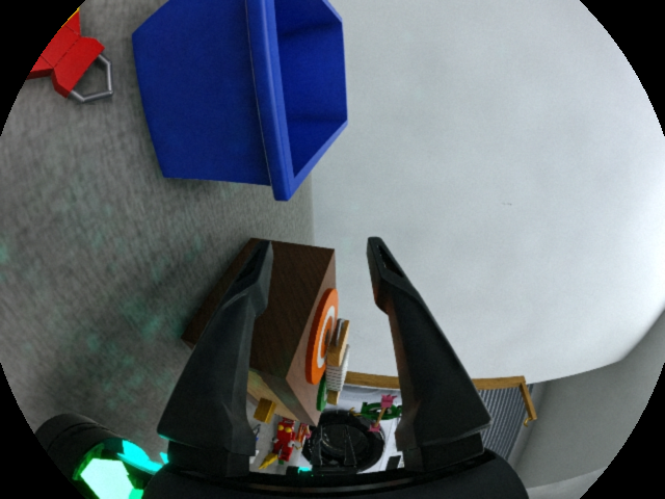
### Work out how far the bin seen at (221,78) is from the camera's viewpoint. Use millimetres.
52 millimetres

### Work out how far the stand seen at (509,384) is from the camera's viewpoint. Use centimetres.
27.1 centimetres

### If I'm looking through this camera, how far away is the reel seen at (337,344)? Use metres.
0.140 metres

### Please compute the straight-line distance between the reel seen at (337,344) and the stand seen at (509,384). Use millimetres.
348 millimetres

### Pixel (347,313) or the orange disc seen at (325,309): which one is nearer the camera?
The orange disc seen at (325,309)

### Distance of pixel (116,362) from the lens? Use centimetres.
6.5 centimetres

